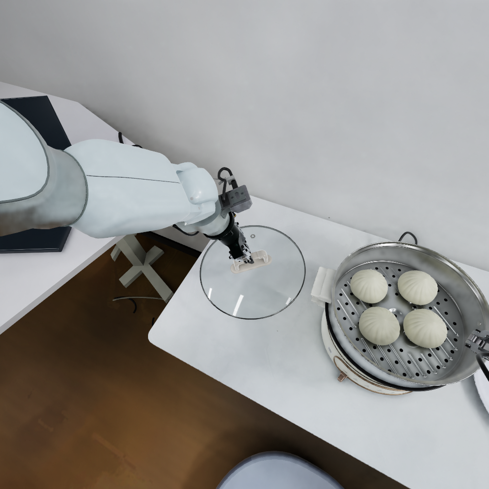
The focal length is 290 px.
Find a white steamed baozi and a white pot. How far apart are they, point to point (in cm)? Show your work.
White steamed baozi: at (372, 282), depth: about 62.5 cm
White pot: at (348, 359), depth: about 59.0 cm
Difference across the image: about 16.4 cm
Depth difference = 62.5 - 59.0 = 3.5 cm
Straight-line distance = sqrt(difference across the image^2 + depth difference^2) = sqrt(16.4^2 + 3.5^2) = 16.8 cm
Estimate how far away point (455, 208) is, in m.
0.733
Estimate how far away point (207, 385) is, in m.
1.402
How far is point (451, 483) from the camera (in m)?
0.584
